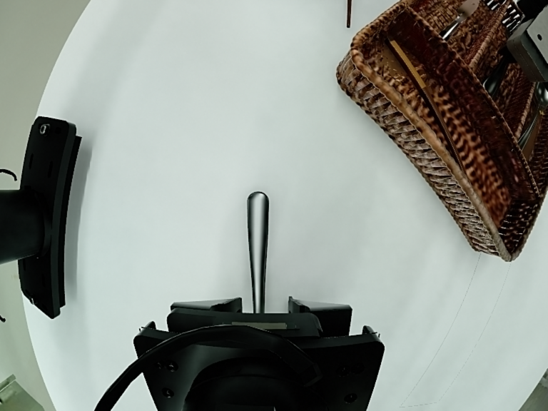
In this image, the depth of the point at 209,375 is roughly 2.7 inches.
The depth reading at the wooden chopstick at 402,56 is 6.3 inches.
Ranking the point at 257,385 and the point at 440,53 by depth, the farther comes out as the point at 440,53.
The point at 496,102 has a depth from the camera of 6.7 inches.
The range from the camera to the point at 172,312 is 3.8 inches.
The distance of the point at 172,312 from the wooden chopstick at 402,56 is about 9.9 inches.
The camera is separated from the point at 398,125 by 6.0 inches.
